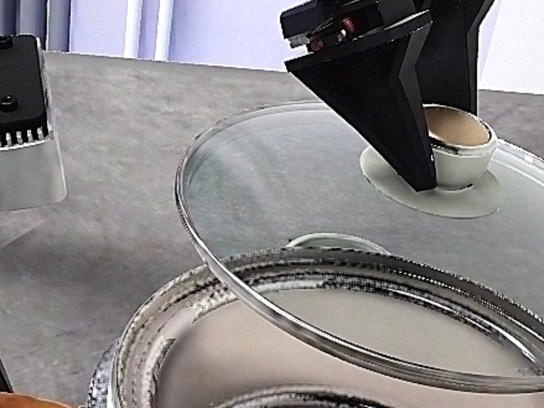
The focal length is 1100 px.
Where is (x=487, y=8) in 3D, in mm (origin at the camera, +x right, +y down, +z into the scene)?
(100, -91, 521)

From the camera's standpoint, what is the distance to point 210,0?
180.7 centimetres

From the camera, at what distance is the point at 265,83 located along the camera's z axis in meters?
1.121

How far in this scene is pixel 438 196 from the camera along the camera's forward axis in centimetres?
49.6

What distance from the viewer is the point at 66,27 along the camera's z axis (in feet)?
5.863

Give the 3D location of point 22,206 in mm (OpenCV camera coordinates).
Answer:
(-69, 1, 305)

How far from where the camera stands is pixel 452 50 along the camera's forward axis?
0.520 meters

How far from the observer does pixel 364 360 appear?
43.0cm

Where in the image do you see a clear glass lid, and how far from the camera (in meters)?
(464, 258), 0.471 meters

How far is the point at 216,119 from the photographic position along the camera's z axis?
1.032 metres

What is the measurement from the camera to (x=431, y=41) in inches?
20.68

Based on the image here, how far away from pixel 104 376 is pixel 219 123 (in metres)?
0.148
